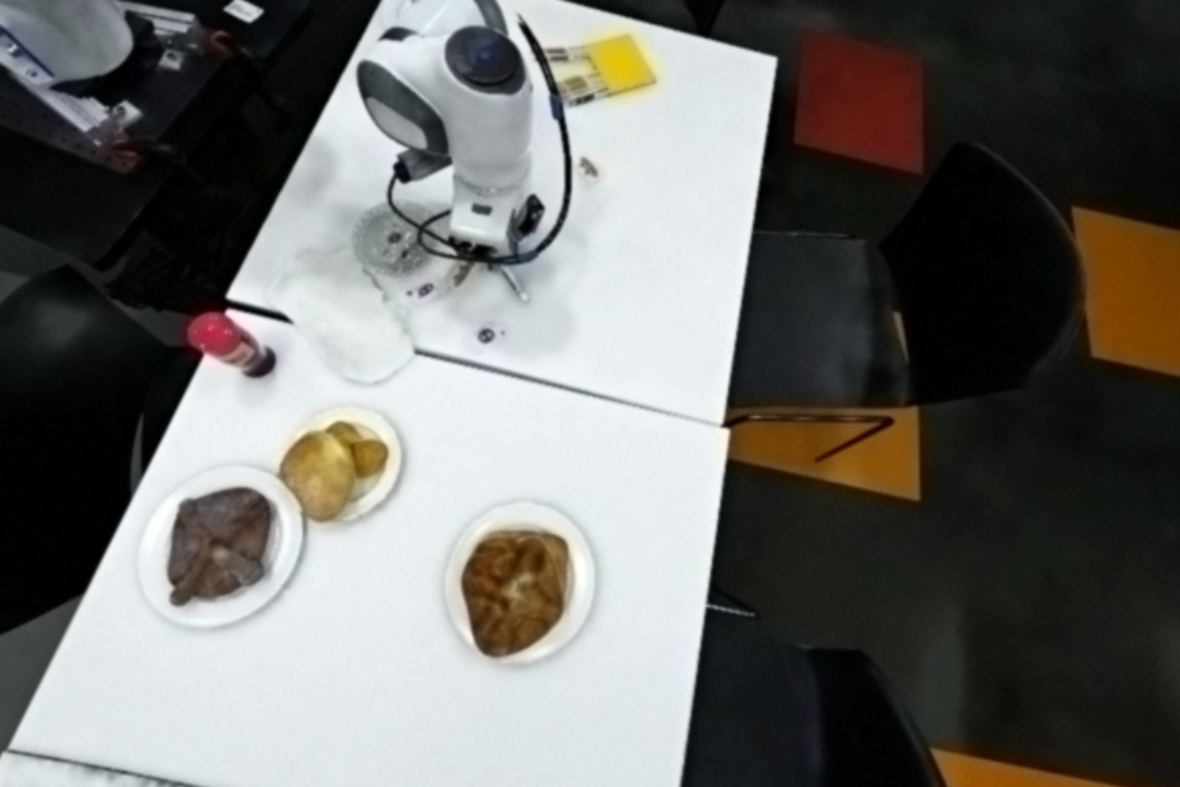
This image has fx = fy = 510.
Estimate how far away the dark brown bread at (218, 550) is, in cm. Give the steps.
Actual span ≈ 12.3 cm
Opposite edges: (218, 492), (218, 597)
Apparent span = 597 - 492 = 105 px
Distance = focal length * actual span / apparent span = 510 * 12.3 / 105 = 59.7 cm
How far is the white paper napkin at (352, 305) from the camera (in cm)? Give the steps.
Actual span ≈ 12.8 cm
Opposite edges: (314, 344), (377, 281)
Apparent span = sqrt((377 - 314)^2 + (344 - 281)^2) = 89 px
Distance = focal length * actual span / apparent span = 510 * 12.8 / 89 = 73.3 cm
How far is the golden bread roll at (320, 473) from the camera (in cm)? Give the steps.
Actual span ≈ 9.9 cm
Opposite edges: (297, 440), (344, 506)
Apparent span = sqrt((344 - 297)^2 + (506 - 440)^2) = 81 px
Distance = focal length * actual span / apparent span = 510 * 9.9 / 81 = 62.3 cm
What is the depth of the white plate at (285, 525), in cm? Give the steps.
Actual span ≈ 18.9 cm
Opposite edges: (180, 485), (258, 610)
Apparent span = sqrt((258 - 180)^2 + (610 - 485)^2) = 147 px
Distance = focal length * actual span / apparent span = 510 * 18.9 / 147 = 65.6 cm
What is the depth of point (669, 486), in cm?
72.1
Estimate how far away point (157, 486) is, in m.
0.662
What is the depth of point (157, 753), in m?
0.574
